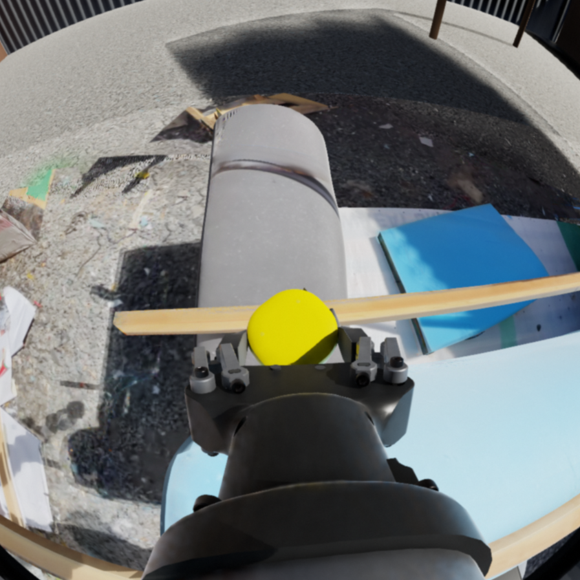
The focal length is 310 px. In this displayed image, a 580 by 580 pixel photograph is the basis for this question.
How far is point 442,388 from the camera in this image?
1.139 feet

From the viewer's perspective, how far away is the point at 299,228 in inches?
20.31

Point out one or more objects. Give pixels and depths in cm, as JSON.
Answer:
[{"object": "white sheets", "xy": [35, 500], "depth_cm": 70.5}, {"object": "wooden plank", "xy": [541, 289], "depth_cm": 39.8}]

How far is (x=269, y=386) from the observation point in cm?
12.0

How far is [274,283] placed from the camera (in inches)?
18.54

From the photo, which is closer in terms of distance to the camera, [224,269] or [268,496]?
[268,496]

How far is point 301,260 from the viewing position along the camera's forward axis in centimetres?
49.8

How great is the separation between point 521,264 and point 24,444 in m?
1.888

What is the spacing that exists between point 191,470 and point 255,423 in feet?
0.697

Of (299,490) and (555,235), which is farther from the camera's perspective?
(555,235)

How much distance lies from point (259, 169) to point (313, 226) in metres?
0.157

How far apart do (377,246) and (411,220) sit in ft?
0.570

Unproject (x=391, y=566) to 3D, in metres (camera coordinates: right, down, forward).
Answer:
(0.014, 0.036, 0.028)

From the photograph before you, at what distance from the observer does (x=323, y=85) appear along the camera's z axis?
1.599 m

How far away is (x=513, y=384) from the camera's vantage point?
31.6 centimetres

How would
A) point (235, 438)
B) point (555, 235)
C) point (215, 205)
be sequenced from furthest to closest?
point (555, 235) > point (215, 205) > point (235, 438)

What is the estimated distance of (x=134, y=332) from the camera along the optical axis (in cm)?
41.6

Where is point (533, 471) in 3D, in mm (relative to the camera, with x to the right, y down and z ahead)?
(243, 182, 205)
